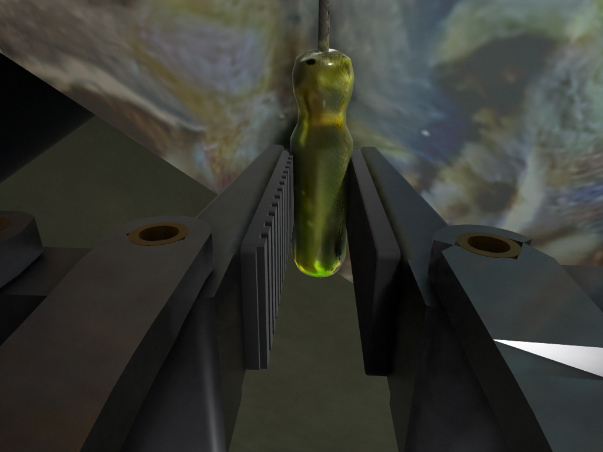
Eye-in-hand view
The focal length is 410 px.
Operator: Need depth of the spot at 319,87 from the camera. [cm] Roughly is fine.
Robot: around 9 cm
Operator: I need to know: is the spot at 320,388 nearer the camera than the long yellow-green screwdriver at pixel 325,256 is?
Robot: no
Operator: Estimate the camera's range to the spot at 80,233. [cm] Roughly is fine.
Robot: around 126 cm
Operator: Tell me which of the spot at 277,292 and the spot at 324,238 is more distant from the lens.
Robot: the spot at 324,238
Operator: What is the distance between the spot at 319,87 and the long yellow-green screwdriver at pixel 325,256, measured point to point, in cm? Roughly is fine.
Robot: around 5 cm
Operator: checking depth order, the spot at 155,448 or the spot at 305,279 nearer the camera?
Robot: the spot at 155,448
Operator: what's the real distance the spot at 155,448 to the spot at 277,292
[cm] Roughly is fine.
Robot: around 3 cm
